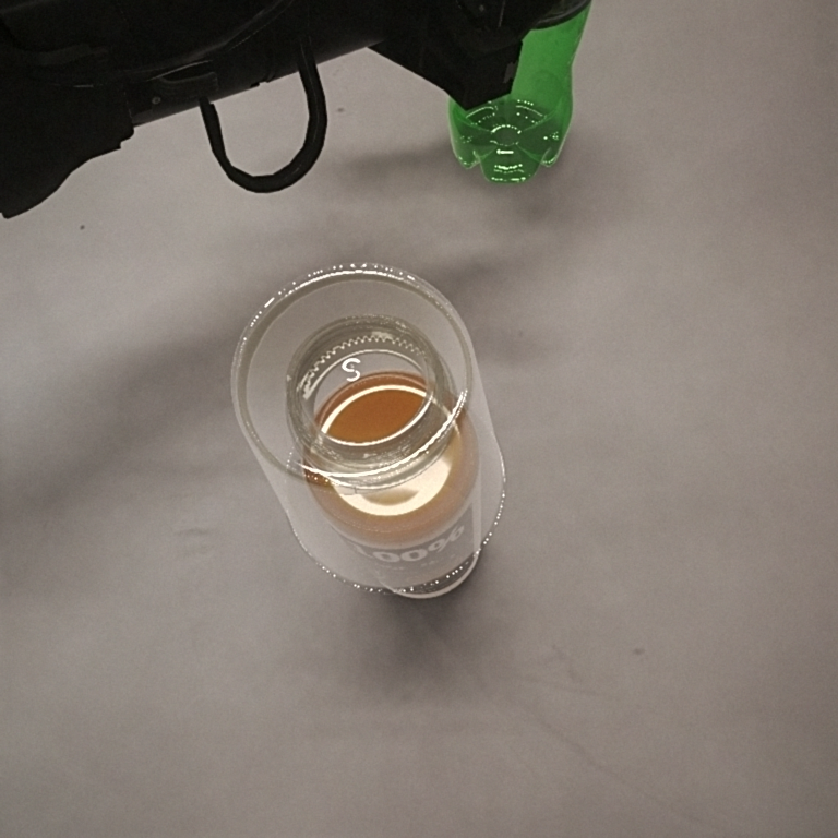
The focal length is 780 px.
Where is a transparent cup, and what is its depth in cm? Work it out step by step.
Location: (370, 348)
Endpoints: (268, 479), (480, 376)
Size in the image = √((480 − 268)² + (479 − 376)²) = 236 px
Physical size ≈ 5.2 cm
Distance from the camera = focal length × physical size ÷ size in the image = 780 × 5.2 ÷ 236 = 17.2 cm
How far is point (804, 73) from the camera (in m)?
0.415
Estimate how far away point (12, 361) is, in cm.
39.2
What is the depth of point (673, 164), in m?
0.402
